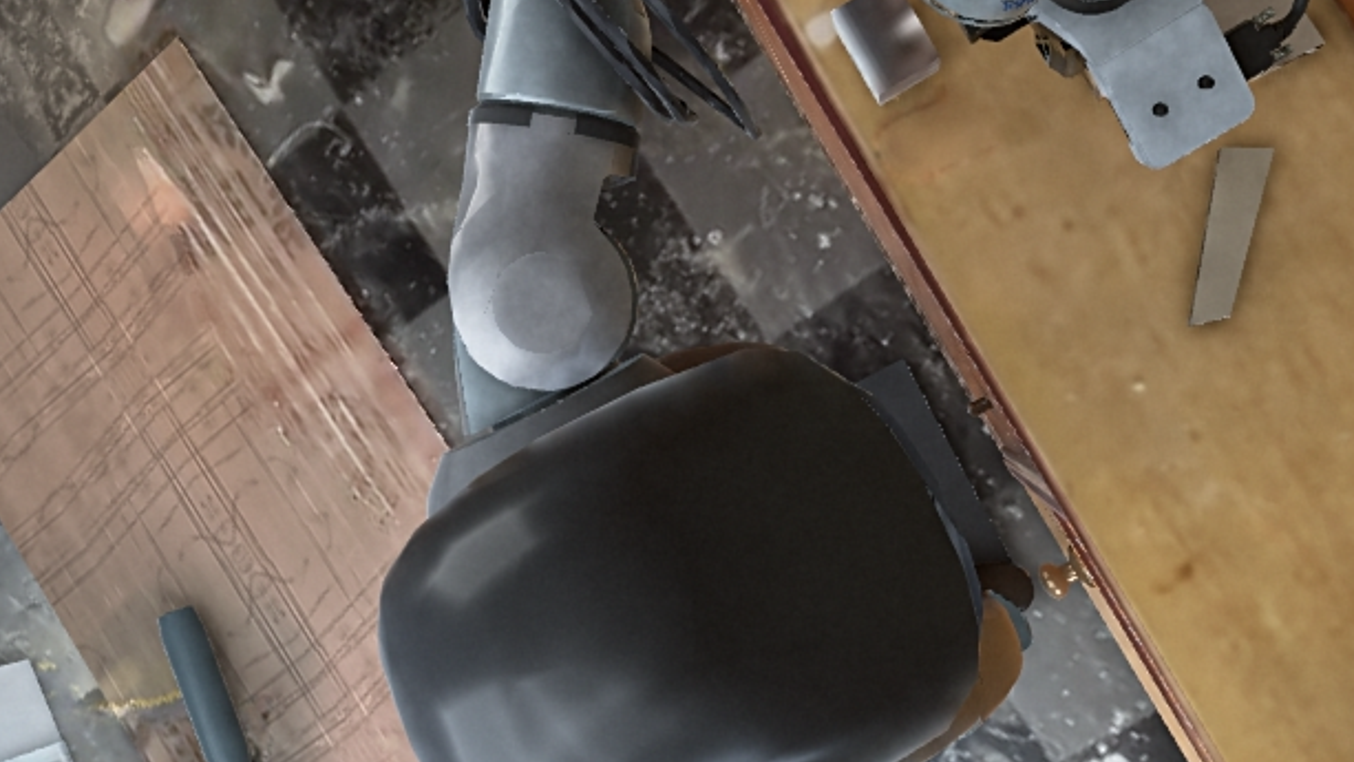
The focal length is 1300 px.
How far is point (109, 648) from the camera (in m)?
1.806
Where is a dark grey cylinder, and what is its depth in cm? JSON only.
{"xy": [219, 707], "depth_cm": 170.1}
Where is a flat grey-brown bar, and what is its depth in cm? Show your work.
Position in the image: (1224, 272)
Edge pixels: (1211, 320), (1246, 148)
Size in the image = √((1246 - 1211)² + (320 - 148)²) = 176 px
Physical size ≈ 8.7 cm
Distance from the camera = focal length · physical size / size in the image = 1300 · 8.7 / 176 = 64.3 cm
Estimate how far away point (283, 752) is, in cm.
172.5
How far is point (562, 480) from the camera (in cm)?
29.0
